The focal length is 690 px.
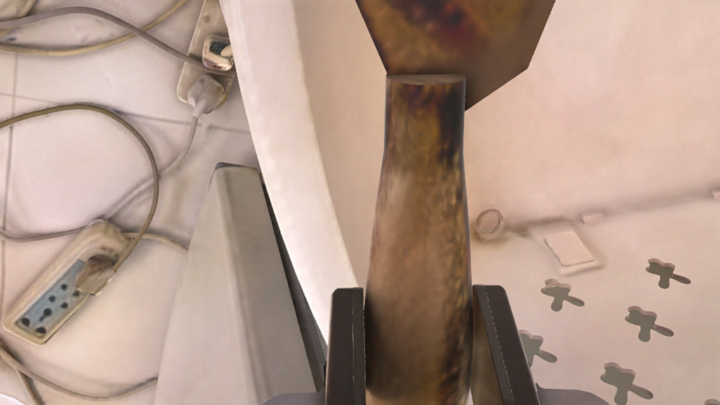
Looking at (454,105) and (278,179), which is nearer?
(454,105)

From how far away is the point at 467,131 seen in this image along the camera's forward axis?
0.971 ft

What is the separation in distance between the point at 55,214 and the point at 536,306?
61.7cm

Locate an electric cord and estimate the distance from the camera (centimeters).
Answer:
[124,37], 67.2 centimeters

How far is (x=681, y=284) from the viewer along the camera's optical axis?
29.1 cm

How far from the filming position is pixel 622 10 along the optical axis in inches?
11.22

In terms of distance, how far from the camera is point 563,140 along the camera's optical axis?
310 mm

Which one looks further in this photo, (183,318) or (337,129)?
(183,318)

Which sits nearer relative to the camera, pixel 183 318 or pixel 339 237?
pixel 339 237

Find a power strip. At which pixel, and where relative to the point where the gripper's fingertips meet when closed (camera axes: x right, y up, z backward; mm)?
[50,316], offset (-359, -103, -638)

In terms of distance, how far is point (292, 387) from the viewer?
44.7 centimetres

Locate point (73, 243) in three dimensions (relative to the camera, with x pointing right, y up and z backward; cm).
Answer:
(-31.3, -4.5, -75.6)

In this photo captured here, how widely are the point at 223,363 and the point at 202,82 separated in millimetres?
292

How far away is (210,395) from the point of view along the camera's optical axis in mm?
527

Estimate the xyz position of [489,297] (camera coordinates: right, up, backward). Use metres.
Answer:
(0.024, -0.018, -0.131)

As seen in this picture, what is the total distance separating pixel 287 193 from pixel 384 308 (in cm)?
7.5

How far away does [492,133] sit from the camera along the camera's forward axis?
0.299 meters

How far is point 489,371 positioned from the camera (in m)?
0.118

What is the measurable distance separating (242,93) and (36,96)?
1.912 ft
